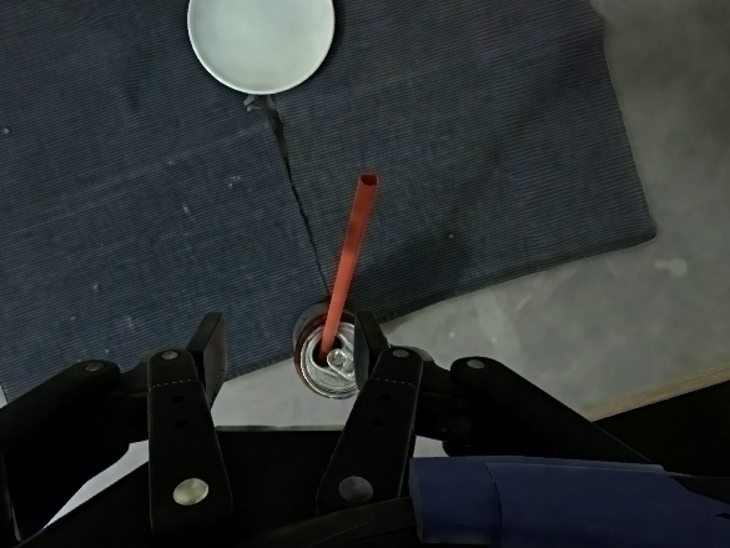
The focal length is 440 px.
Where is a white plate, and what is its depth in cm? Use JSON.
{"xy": [238, 9], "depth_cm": 42.4}
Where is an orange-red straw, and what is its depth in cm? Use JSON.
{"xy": [347, 269], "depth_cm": 23.7}
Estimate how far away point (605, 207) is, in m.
0.440
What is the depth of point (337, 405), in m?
0.442
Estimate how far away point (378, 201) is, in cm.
43.6
